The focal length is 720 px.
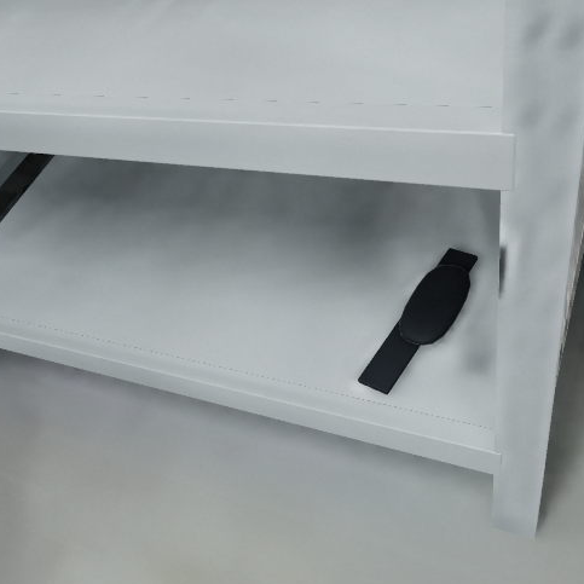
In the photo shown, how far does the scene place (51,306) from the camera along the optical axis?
3.564ft

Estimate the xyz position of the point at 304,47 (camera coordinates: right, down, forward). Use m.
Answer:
(0.008, -0.208, 0.620)

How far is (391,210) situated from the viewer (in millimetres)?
1083

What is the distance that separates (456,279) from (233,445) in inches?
16.12

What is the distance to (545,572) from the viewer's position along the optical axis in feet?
2.963

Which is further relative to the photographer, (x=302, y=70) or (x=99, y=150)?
(x=99, y=150)

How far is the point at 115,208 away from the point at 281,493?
1.811 ft

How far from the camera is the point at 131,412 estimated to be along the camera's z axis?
3.803 ft

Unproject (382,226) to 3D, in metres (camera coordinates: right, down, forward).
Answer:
(0.126, -0.094, 1.065)

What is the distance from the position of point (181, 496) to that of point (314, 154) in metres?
0.654

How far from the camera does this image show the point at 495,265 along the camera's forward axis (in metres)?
0.980

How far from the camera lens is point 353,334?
0.946 m

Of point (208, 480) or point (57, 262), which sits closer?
point (208, 480)

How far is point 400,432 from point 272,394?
16.2 centimetres

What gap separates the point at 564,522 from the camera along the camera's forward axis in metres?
0.939

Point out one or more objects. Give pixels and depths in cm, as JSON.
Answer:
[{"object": "black strap", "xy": [441, 304], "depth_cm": 92.2}]

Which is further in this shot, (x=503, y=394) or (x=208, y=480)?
(x=208, y=480)

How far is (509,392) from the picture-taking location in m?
0.714
